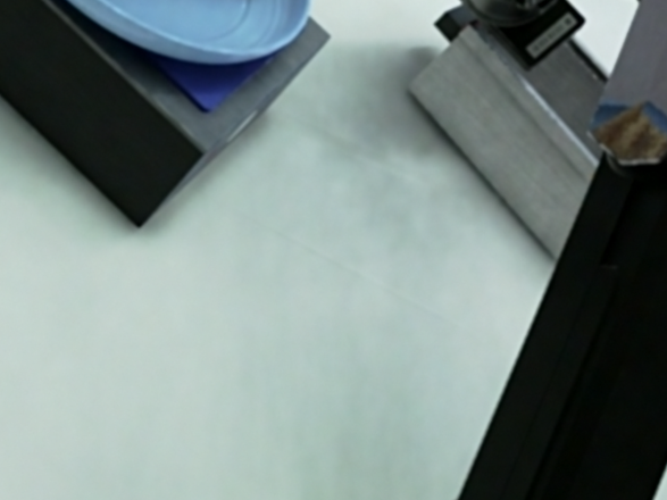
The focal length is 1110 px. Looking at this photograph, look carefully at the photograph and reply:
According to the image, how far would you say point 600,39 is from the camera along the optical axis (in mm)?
1110

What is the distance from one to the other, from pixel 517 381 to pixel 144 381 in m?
0.187

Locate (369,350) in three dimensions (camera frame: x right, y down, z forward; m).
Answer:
(0.021, 0.059, 0.668)

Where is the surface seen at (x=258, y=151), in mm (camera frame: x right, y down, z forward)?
(-48, -63, 707)

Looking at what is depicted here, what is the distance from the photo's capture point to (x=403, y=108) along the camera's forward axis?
0.836 metres

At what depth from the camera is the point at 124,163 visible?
584mm

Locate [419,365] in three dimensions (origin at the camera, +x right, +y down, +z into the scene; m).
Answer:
(0.051, 0.070, 0.687)

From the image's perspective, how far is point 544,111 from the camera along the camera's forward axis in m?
0.796

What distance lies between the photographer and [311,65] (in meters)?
0.796

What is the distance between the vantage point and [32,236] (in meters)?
0.559

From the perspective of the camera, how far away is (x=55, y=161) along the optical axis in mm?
596

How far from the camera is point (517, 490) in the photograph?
450 mm

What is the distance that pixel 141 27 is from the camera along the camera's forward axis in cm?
52.9
